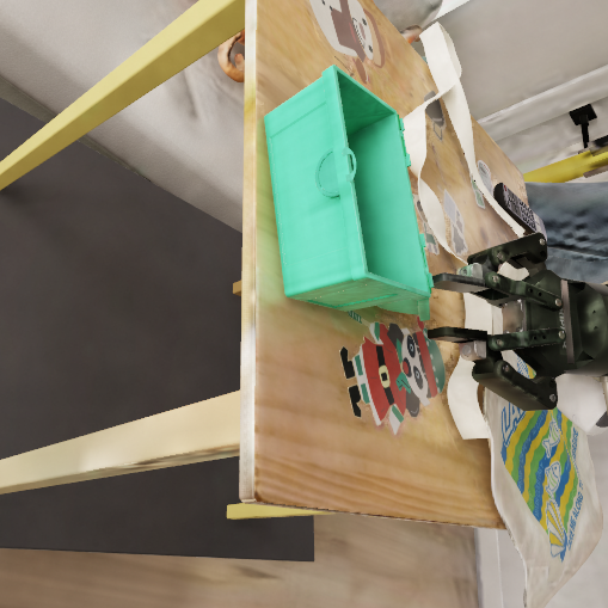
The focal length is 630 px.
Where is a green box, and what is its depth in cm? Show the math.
Position in the image: (343, 160)
Opposite edges: (332, 64), (361, 307)
Span in the image = √((361 − 332)² + (307 − 64)²) = 245 px
Real span ≈ 15.3 cm
Depth = focal length × real span ÷ span in the image = 630 × 15.3 ÷ 245 = 39.3 cm
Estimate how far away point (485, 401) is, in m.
0.525
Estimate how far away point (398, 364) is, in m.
0.476
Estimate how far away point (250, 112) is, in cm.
42.3
